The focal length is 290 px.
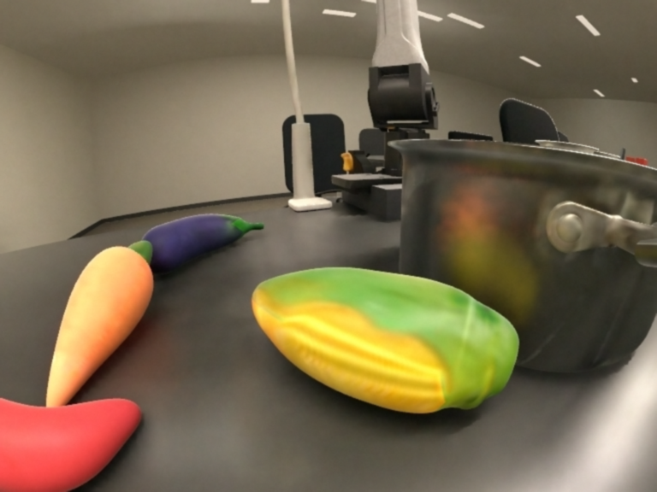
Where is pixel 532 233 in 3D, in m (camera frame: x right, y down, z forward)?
(0.062, -0.004, 0.072)

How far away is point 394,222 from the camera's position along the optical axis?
1.002ft

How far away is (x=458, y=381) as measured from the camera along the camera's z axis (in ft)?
0.20

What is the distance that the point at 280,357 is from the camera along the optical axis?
111 millimetres

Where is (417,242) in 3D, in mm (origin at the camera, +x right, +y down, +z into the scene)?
(39, -2, 121)

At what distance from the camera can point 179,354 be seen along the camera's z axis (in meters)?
0.11

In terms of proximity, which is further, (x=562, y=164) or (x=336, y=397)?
(x=336, y=397)

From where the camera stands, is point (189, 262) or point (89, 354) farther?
point (189, 262)

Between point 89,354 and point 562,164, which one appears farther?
point 89,354

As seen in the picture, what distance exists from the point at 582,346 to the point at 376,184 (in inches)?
11.18

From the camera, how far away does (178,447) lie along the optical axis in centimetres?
6.5

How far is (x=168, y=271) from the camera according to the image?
186 mm

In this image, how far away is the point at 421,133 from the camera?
1.087 ft

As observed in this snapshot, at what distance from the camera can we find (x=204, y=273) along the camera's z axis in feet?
0.63

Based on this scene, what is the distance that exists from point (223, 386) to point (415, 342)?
73 millimetres

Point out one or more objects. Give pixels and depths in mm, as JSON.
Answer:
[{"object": "orange carrot", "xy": [92, 330], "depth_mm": 87}, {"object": "purple eggplant", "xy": [180, 247], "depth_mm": 190}]

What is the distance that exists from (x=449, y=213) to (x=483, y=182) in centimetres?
1.9

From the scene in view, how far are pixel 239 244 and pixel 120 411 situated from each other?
19.8cm
